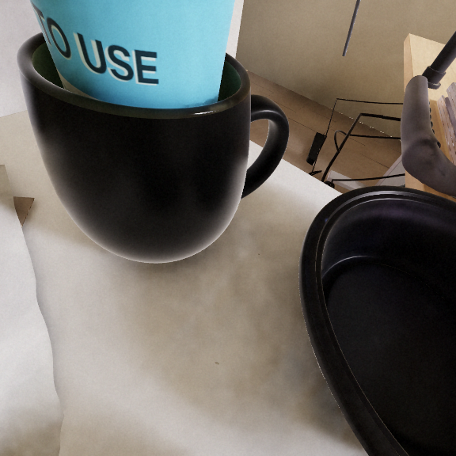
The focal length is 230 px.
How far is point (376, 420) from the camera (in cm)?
8.4
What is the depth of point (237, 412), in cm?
12.1
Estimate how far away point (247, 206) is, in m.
0.210
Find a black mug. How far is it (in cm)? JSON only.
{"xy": [183, 205], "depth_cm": 9.9}
